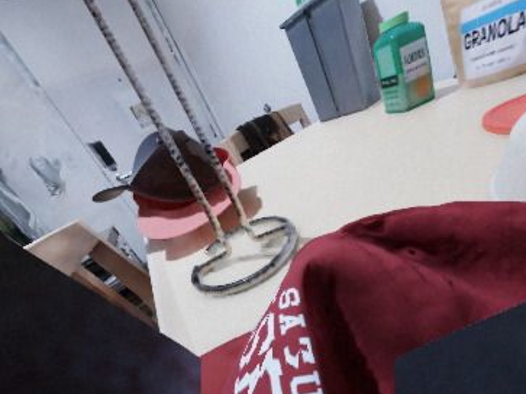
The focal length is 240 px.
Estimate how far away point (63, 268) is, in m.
0.34
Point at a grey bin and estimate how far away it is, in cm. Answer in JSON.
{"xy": [316, 28], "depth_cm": 73.1}
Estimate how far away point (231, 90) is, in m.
1.73
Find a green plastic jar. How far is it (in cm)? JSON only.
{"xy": [403, 49], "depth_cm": 49.6}
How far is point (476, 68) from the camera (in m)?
0.47
